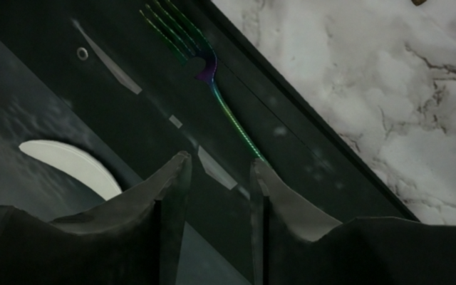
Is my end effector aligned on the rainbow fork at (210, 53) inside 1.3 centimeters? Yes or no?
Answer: No.
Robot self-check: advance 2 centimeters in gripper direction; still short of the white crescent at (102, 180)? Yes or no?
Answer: Yes.
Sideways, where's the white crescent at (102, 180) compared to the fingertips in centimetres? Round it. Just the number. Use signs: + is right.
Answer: -10
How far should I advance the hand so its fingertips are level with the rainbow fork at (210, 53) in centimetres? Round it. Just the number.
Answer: 10
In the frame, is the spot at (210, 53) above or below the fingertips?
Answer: Above.
